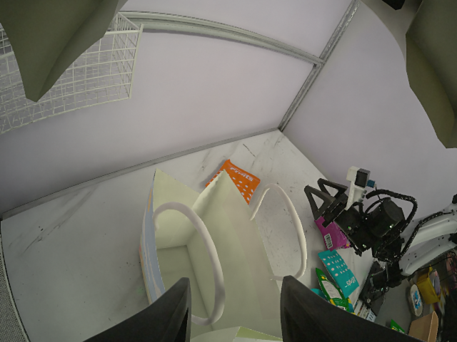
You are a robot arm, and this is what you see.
Which direction and how far sideways to align the fingertips with the white wire basket located at [115, 23]? Use m. Positive means left.
Answer:
0.172
Please find the distance between pixel [108, 243] and the gripper's fingertips. Use m.
Answer:
0.394
I'm aiming for pixel [202, 18]: left or right from here?
Answer:
left
Say whether the arm needs to shift left or right to align with pixel [53, 303].
Answer:
left
How far ahead of the fingertips is pixel [202, 18], measured along the gripper's pointing direction? Use m.
Answer:
0.307
